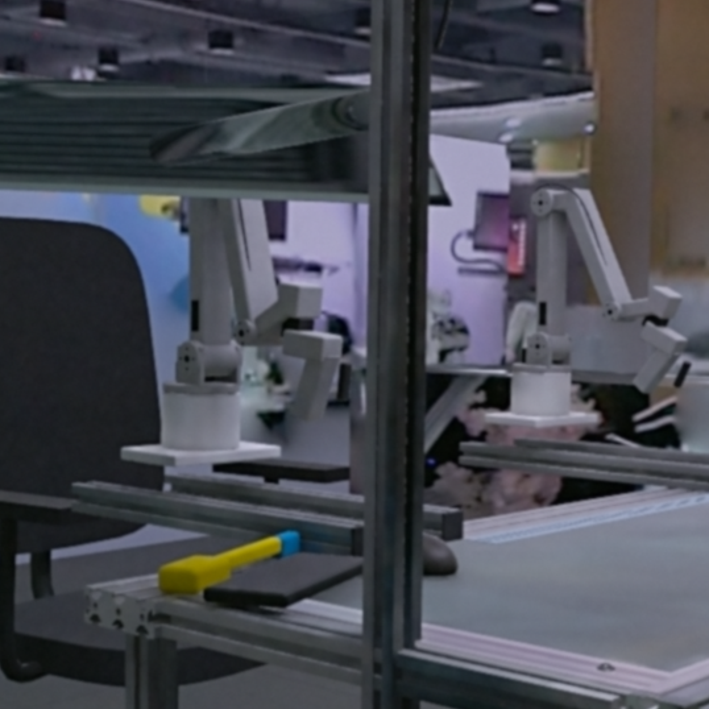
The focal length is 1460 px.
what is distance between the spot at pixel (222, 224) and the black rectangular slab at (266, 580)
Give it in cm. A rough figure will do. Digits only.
49
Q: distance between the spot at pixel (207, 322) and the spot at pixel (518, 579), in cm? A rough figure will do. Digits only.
50
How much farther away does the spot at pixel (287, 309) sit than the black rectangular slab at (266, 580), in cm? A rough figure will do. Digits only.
31
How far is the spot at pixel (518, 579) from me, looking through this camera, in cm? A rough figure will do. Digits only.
122
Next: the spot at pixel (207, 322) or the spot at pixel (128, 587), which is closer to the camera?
spot at pixel (128, 587)
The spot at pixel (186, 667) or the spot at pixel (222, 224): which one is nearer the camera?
spot at pixel (222, 224)
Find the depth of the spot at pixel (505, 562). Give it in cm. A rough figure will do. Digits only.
130
